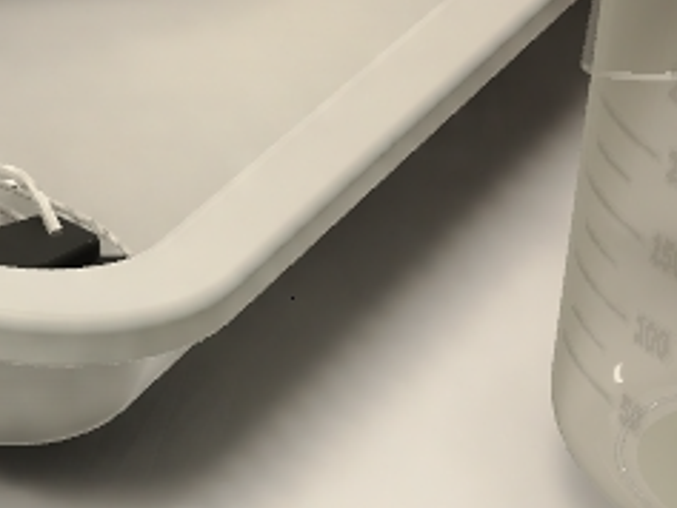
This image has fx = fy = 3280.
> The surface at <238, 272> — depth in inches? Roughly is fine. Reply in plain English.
It's roughly 16 in from the lens.
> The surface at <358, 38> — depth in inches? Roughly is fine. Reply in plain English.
It's roughly 21 in from the lens.
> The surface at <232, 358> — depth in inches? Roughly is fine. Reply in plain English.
It's roughly 18 in from the lens.
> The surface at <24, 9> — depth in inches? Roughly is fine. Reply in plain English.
It's roughly 20 in from the lens.
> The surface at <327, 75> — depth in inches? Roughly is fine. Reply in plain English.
It's roughly 20 in from the lens.
